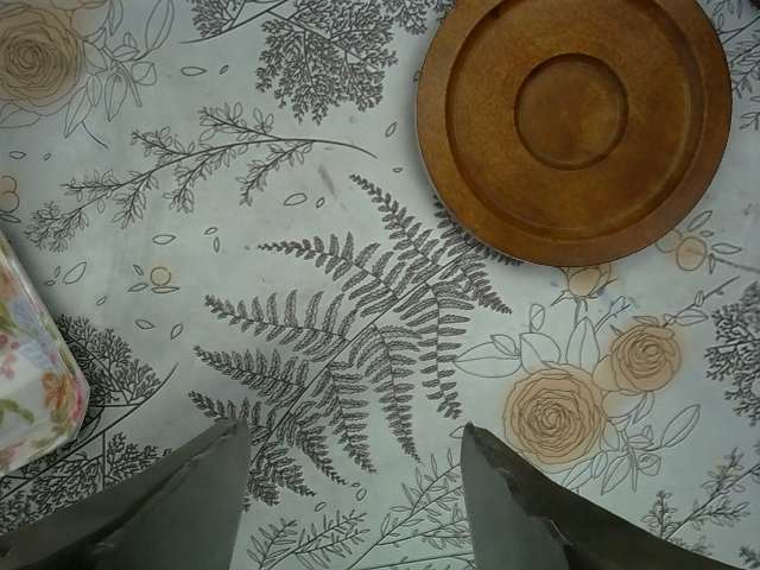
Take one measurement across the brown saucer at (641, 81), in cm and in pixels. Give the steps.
Physical size ≈ 11.0 cm
Edge pixels: (415, 133), (728, 133)
Size in the image = 728 − 415 = 313 px
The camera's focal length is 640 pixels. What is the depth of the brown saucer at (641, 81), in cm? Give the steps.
Depth = focal length × physical size / size in the image = 640 × 11.0 / 313 = 22.5 cm
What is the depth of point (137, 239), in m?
0.241
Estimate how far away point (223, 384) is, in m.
0.247
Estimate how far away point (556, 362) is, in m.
0.246
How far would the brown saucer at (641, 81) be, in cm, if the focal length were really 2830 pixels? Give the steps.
Depth = focal length × physical size / size in the image = 2830 × 11.0 / 313 = 99.5 cm
